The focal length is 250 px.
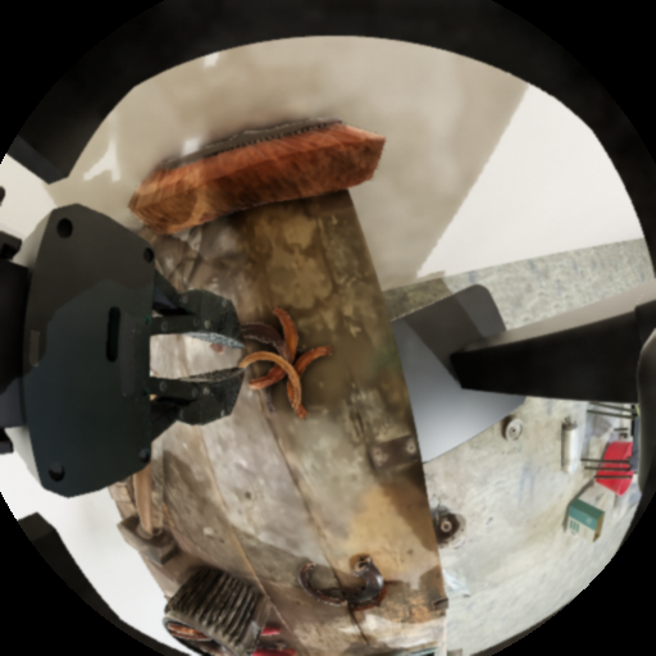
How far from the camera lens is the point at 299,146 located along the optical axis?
23.7cm

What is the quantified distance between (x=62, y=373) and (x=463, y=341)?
1045 millimetres

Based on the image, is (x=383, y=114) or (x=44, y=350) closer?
(x=44, y=350)

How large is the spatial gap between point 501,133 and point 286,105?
42.2cm

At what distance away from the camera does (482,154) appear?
38.1 centimetres

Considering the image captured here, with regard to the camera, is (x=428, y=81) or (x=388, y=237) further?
(x=388, y=237)

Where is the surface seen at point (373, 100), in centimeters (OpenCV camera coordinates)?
(6.6, -33.1, 25.8)

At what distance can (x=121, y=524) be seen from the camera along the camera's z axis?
213 millimetres

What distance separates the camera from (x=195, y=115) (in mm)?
216

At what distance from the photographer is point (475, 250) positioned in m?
0.958

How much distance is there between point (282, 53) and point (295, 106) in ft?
0.295

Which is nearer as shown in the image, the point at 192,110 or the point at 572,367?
the point at 192,110

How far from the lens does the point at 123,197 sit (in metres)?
0.289

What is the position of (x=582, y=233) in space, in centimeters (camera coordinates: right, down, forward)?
(158.2, -58.6, 91.4)

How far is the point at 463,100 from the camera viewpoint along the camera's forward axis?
249 mm

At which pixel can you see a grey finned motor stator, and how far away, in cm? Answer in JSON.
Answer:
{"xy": [232, 597], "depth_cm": 18.0}

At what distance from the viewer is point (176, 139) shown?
9.36 inches

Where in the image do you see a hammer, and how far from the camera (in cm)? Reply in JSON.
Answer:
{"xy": [146, 534], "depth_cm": 21.8}

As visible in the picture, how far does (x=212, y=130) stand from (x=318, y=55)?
17.5cm
